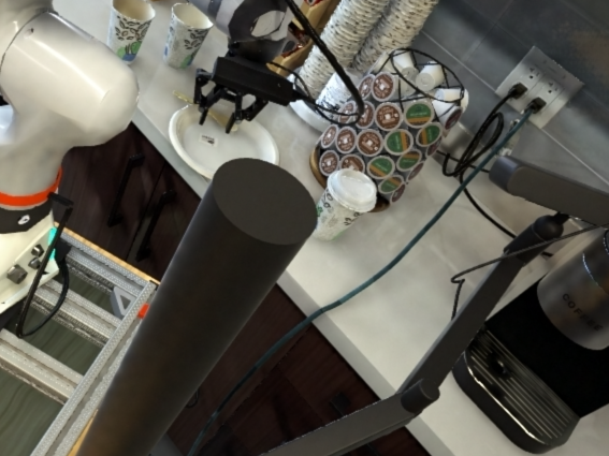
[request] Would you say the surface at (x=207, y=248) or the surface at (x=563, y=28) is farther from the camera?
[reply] surface at (x=563, y=28)
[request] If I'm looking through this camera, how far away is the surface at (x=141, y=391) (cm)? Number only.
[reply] 17.7
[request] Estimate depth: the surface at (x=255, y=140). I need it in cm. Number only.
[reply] 121.1
